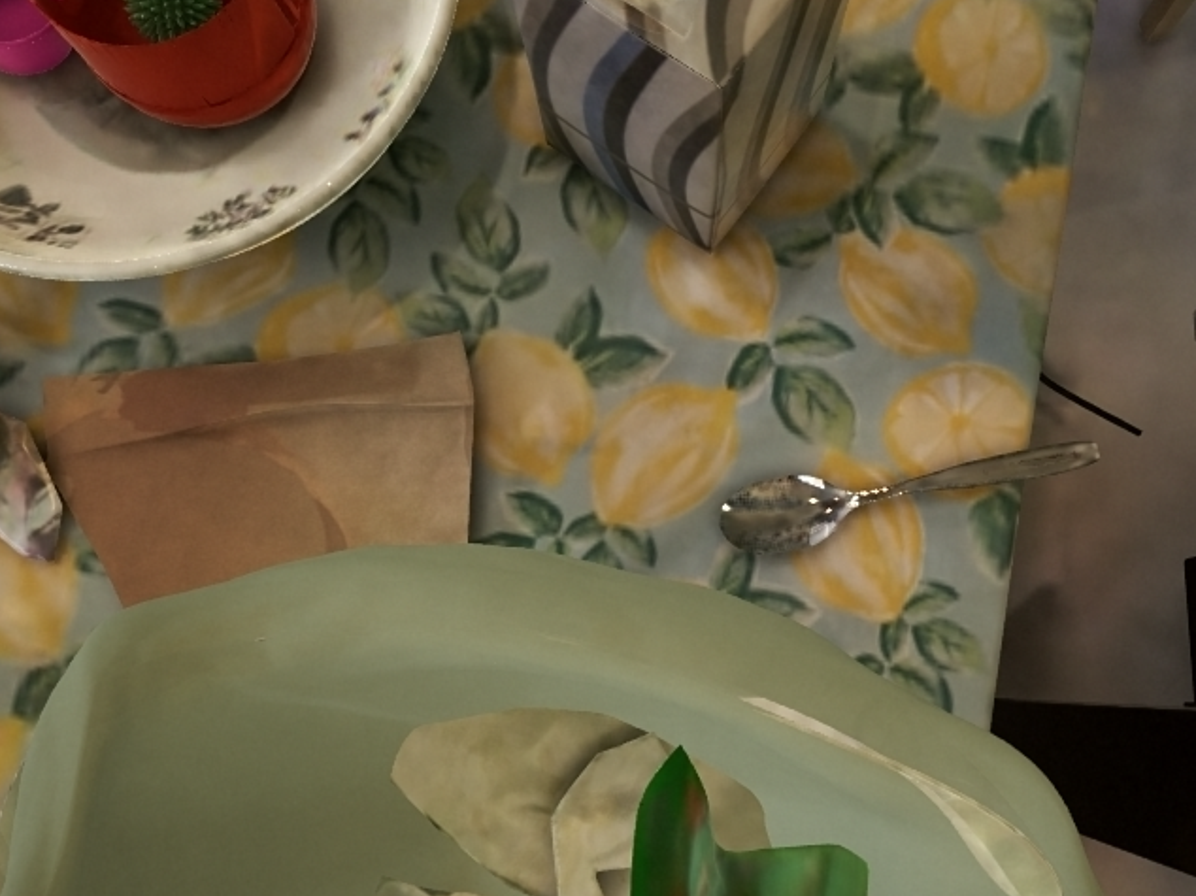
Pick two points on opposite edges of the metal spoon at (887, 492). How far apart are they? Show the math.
True span ≈ 20.8 cm
Endpoints: (720, 526), (1097, 451)
Span in pixels = √((1097 - 720)² + (526 - 451)²) = 384 px
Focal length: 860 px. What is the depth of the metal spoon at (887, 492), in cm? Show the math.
Distance = focal length · true span / span in pixels = 860 · 20.8 / 384 = 46.6 cm
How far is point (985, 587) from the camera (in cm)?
44.7
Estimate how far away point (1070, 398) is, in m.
1.235
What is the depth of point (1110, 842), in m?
0.675
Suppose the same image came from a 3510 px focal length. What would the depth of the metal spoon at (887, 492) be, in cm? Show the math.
Distance = focal length · true span / span in pixels = 3510 · 20.8 / 384 = 190.1 cm
